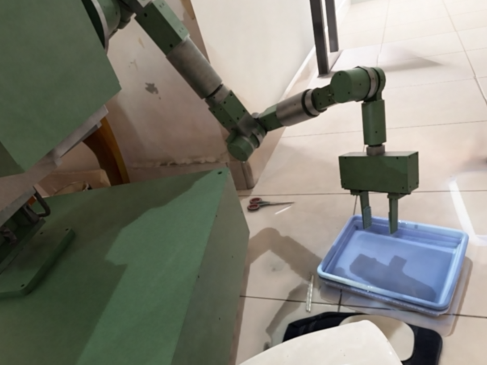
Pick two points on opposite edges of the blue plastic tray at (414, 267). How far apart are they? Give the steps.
Physical size ≈ 26.3 cm
Edges: (336, 238), (459, 272)
Size in pixels = √((459 − 336)² + (272 − 238)²) = 128 px
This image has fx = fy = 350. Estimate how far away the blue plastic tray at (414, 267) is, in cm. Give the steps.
Distance = focal length × physical size / size in pixels = 350 × 26.3 / 128 = 71.9 cm
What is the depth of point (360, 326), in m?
0.445
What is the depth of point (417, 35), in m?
2.107
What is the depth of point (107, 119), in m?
1.142
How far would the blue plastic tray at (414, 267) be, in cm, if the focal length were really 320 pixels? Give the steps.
Distance = focal length × physical size / size in pixels = 320 × 26.3 / 128 = 65.8 cm
